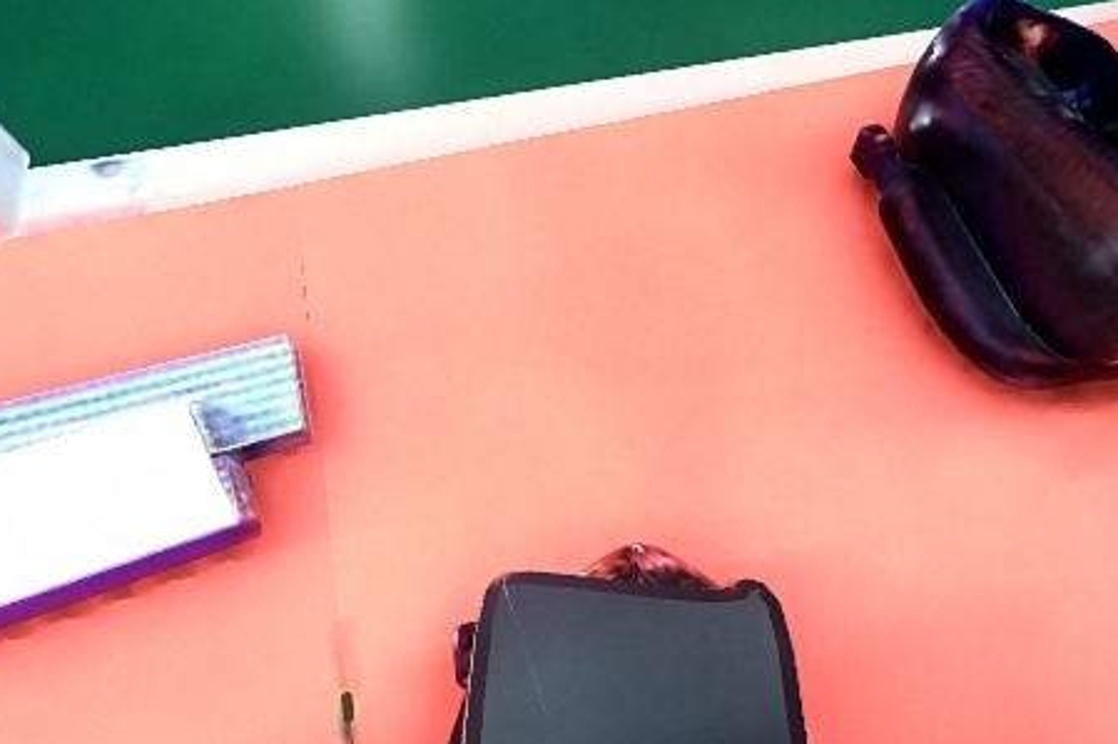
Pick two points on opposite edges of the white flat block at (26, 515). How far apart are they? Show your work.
Real size ≈ 3.6 cm
Endpoints: (4, 452), (60, 609)
Size in pixels = sqrt((60 - 4)^2 + (609 - 452)^2) = 167 px
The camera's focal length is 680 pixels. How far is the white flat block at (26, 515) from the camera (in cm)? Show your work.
Distance = focal length * real size / size in pixels = 680 * 3.6 / 167 = 14.7 cm
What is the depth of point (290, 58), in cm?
25.4
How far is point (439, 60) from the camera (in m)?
0.257
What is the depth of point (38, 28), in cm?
25.5
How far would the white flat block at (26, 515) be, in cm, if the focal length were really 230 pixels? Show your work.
Distance = focal length * real size / size in pixels = 230 * 3.6 / 167 = 5.0 cm
